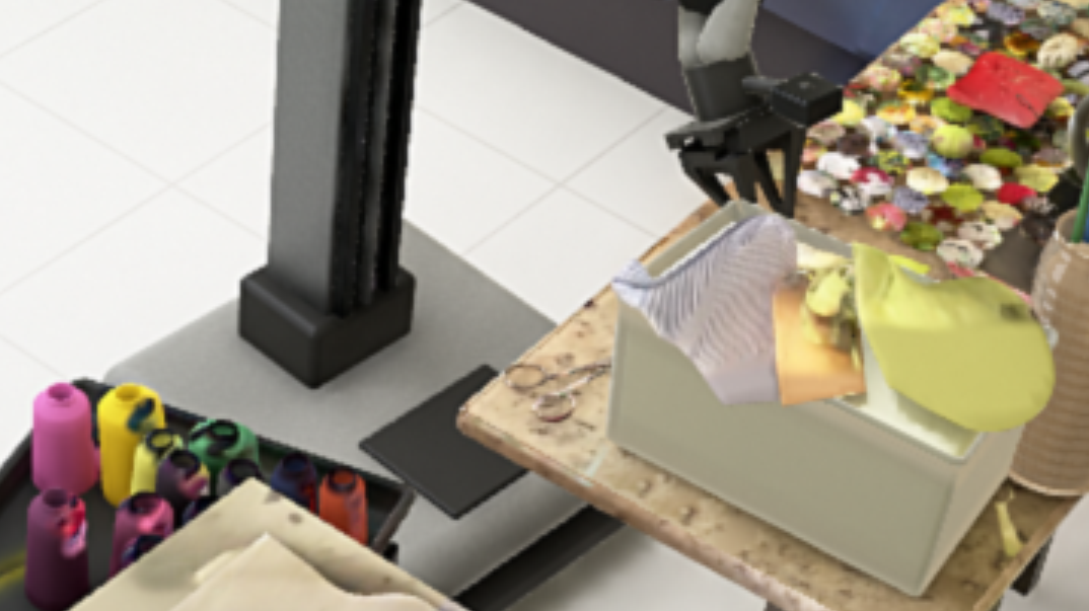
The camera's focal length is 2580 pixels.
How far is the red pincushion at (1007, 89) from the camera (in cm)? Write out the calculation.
Actual size ≈ 7.7 cm
Opposite edges: (967, 74), (1048, 105)
Apparent size = √((1048 − 967)² + (105 − 74)²) = 87 px
Distance = focal length × actual size ÷ apparent size = 2580 × 7.7 ÷ 87 = 228.3 cm
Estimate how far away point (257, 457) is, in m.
2.049
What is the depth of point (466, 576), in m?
2.704
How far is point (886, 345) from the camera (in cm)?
180.7
